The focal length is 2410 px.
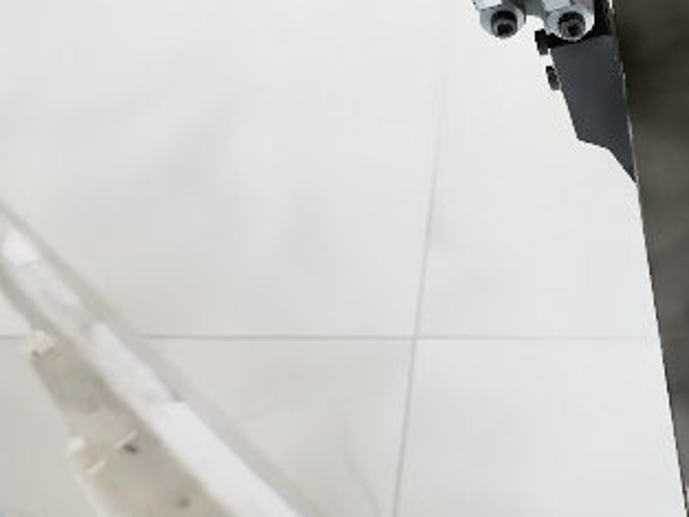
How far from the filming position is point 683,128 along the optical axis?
1.525 ft

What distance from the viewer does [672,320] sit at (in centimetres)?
43.4

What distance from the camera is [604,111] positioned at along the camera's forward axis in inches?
19.17

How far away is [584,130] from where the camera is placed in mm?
491
